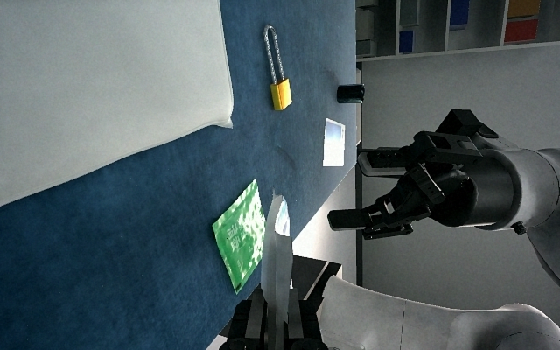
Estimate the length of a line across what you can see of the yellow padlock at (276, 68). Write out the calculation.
Physical span: about 10.1 cm
Edge pixels: (270, 23), (283, 109)
Span in pixels = sqrt((283 - 270)^2 + (109 - 23)^2) = 87 px
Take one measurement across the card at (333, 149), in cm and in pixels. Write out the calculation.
Physical span: about 9.1 cm
Edge pixels: (333, 166), (335, 121)
Span in pixels = sqrt((335 - 333)^2 + (166 - 121)^2) = 45 px
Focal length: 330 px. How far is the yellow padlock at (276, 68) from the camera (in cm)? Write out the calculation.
Distance from the camera = focal length * physical span / span in pixels = 330 * 10.1 / 87 = 38.3 cm
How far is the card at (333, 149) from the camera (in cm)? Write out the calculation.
Distance from the camera = focal length * physical span / span in pixels = 330 * 9.1 / 45 = 66.7 cm
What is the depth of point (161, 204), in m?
0.256
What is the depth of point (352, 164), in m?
0.832
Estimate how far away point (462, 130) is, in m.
0.349
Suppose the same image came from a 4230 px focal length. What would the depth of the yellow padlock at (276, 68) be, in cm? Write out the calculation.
Distance from the camera = focal length * physical span / span in pixels = 4230 * 10.1 / 87 = 491.1 cm
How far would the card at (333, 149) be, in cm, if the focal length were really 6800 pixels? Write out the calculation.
Distance from the camera = focal length * physical span / span in pixels = 6800 * 9.1 / 45 = 1375.1 cm
